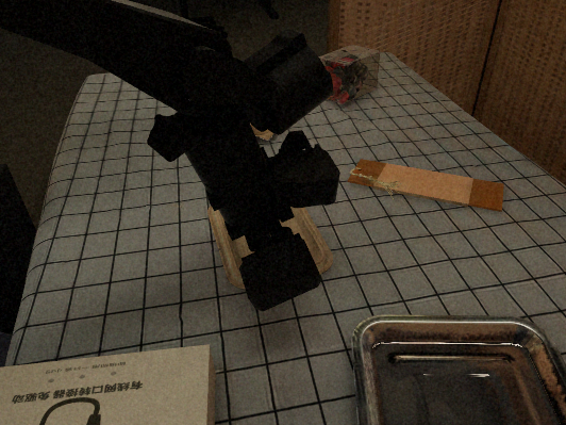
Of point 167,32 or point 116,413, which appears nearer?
point 167,32

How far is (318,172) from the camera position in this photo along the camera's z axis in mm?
418

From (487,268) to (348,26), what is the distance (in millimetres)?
969

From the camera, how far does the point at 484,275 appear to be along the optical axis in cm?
51.2

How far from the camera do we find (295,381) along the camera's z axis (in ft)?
1.355

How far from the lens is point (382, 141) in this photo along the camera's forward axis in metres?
0.769

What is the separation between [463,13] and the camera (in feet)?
3.978

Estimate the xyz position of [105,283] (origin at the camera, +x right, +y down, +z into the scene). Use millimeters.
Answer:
(-195, 79, 524)

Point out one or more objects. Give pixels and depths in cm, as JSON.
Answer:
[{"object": "beige strip", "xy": [467, 193], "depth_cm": 63.4}]

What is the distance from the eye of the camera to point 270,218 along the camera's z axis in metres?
0.419

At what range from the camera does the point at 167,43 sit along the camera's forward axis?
11.35 inches

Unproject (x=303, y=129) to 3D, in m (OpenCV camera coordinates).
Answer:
(0.037, -0.144, 0.819)

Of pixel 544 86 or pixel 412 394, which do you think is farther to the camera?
pixel 544 86

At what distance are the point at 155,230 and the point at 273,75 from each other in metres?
0.305

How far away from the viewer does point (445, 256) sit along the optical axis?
53.8cm

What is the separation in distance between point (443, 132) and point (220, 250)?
1.502 ft

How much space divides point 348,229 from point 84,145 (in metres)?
0.475

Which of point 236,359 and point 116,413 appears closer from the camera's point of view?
point 116,413
